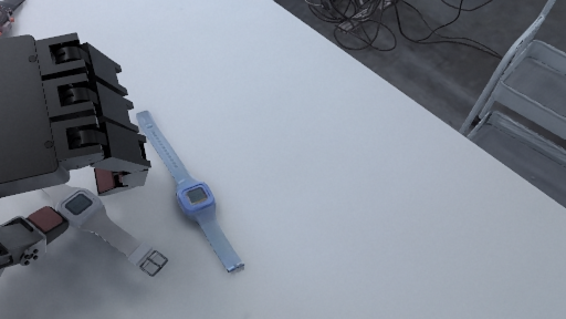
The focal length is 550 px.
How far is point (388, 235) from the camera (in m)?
0.566
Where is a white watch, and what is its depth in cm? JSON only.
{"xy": [90, 206], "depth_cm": 49.9}
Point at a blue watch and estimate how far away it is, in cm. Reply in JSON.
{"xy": [199, 209], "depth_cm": 54.0}
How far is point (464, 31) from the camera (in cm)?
219.0
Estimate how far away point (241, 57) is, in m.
0.714
